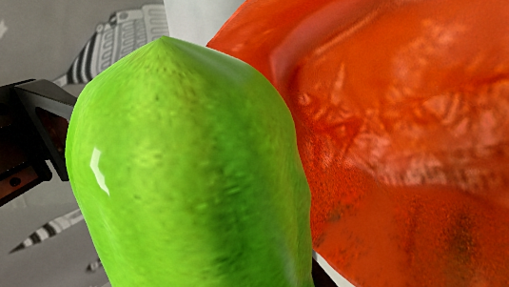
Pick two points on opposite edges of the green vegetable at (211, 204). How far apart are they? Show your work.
Physical span ≈ 4.0 cm
Endpoints: (90, 234), (307, 181)
Span in pixels = √((307 − 90)² + (234 − 181)²) = 223 px
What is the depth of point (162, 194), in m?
0.04
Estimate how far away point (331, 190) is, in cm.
22.3
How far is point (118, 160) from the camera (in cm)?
3.6
